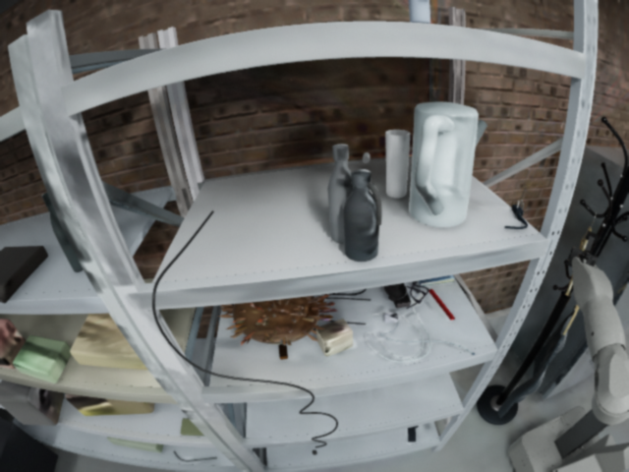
From this vantage point, how far off is the spot at pixel (475, 63)? In cm, please.

approximately 98.2 centimeters

How far away from the viewer does the white jug at pixel (442, 184) sit? In cm, please.

approximately 61.9 centimeters

How much is the distance from the brown spiky ball at pixel (265, 318) to the white jug at pixel (442, 184)? In cm, please.

approximately 54.4 centimeters

checking depth order, the dark grey bottle at pixel (356, 242) or the brown spiky ball at pixel (265, 318) nearer the camera?

the dark grey bottle

At what distance from the camera does the cream box at pixel (336, 336) appear? In cm, please.

approximately 86.9 centimeters

Give the depth of the spot at pixel (439, 399) relative to the camera. In cm, please.

approximately 111.9 centimeters

